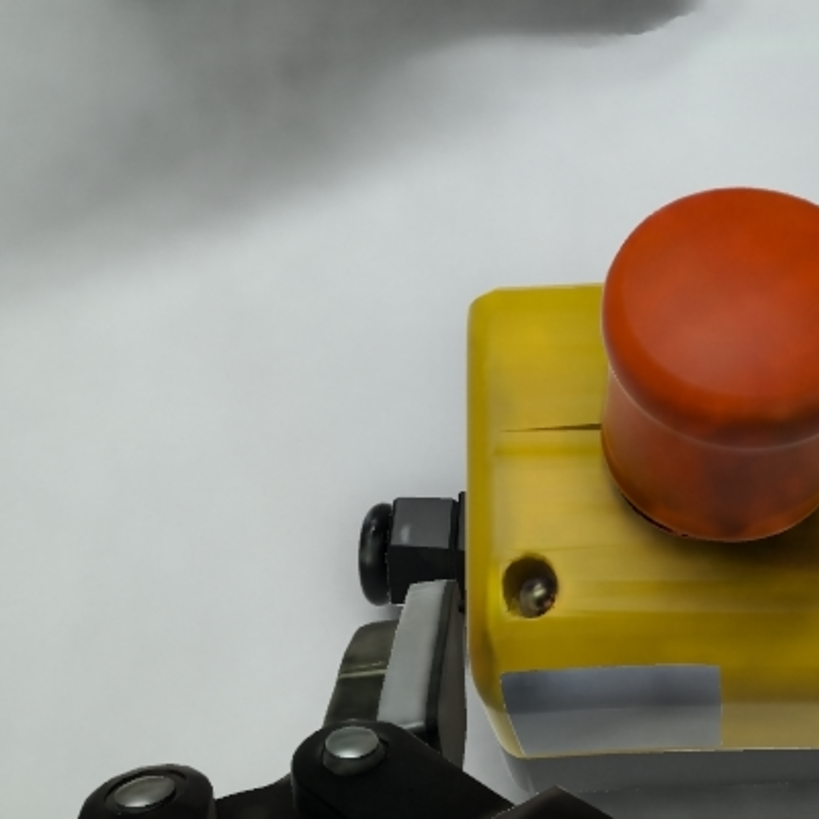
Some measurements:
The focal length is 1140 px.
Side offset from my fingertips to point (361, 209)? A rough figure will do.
It comes to 7cm left.
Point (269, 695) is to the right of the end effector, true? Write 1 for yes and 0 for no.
0
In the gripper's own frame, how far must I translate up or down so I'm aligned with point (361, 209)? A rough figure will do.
You'd move 4cm up.
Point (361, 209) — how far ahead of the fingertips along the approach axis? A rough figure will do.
It's 14cm.
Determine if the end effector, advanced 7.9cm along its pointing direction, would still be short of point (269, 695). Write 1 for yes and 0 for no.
0
